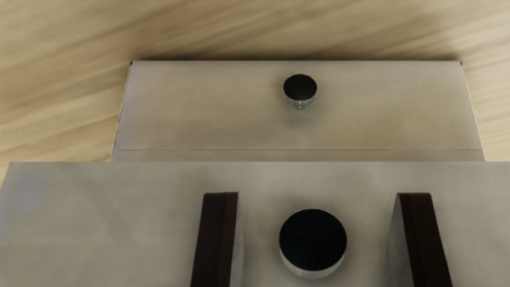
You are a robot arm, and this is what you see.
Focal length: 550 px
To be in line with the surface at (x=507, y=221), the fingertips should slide 5 cm to the right.
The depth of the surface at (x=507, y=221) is 14 cm.
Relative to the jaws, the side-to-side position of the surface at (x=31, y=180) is 7 cm to the left.
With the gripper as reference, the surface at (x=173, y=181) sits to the left.
